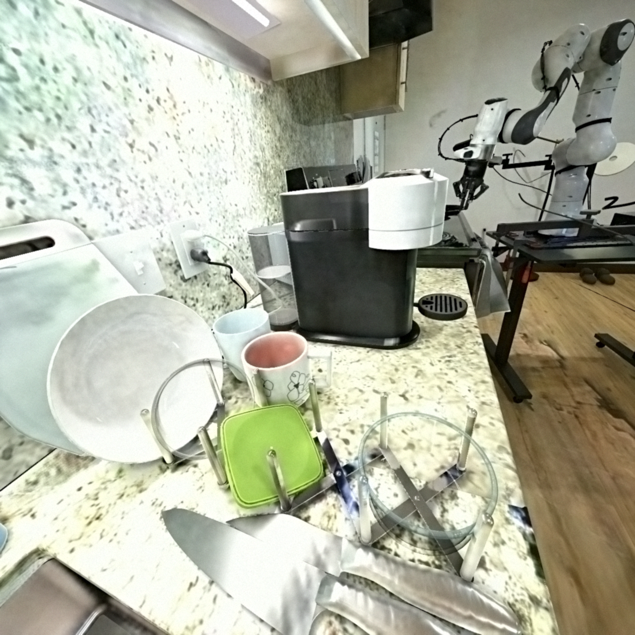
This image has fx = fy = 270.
[request] which of the steel knife at 259,566 and the kitchen knife at 450,602 does the camera see from farther away
[reply] the steel knife
[request] Estimate depth: the dish rack at 361,513. Give it in millimeters.
[reply] 236 millimetres from the camera.
[request] Tell me how far into the scene the coffee maker at 353,295 sits, measured from the camera. Give it in millimeters.
[reply] 521 millimetres, roughly.
[request] Tell me the distance between the camera and the spot at pixel 320,424. Give it in millimeters.
[reply] The depth is 363 millimetres.
[request] Distance from the spot at pixel 412,606 to the kitchen knife at 450,602? Give it in millimeters.
[reply] 29 millimetres
[request] What depth would a depth sensor at the camera report for the spot at pixel 288,594? Give it in millimeters.
[reply] Around 232 millimetres.
[request] Quick one: the spot at pixel 605,455 or the spot at pixel 152,206, which is farther out from the camera?
[reply] It's the spot at pixel 605,455.
